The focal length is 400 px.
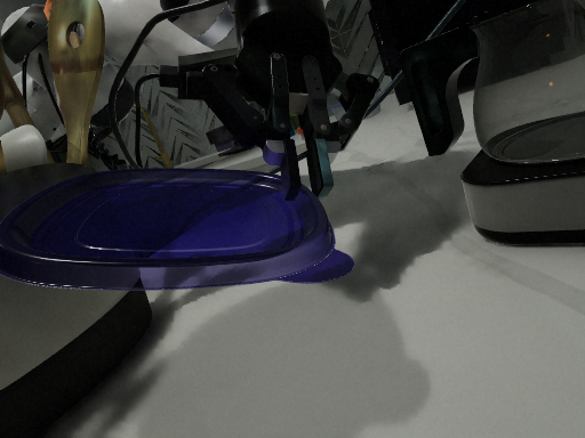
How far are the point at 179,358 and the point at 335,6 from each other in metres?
1.642

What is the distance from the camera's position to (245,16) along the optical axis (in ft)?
0.984

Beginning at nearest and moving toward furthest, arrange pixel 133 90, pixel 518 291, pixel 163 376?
1. pixel 518 291
2. pixel 163 376
3. pixel 133 90

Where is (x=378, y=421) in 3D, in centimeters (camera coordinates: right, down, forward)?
(3.8, 8.8, 17.6)

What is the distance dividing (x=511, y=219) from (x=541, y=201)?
2.1cm

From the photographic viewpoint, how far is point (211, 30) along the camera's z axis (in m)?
0.416

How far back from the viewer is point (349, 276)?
310 mm

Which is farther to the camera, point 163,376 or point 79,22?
point 79,22

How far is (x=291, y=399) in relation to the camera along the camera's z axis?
0.680 feet

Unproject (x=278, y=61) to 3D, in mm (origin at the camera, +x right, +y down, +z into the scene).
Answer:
(-10, -113, 288)

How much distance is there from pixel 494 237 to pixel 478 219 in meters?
0.016

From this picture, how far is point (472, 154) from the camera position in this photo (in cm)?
48.9

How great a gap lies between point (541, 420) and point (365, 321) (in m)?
0.110

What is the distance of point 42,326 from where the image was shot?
25.9 centimetres

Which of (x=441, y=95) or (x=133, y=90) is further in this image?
(x=133, y=90)

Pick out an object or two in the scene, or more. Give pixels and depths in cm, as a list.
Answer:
- light wooden spoon [72,62]: 33.6 cm
- purple lid [70,249]: 18.9 cm

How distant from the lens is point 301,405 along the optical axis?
20.1cm

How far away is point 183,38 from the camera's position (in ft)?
1.886
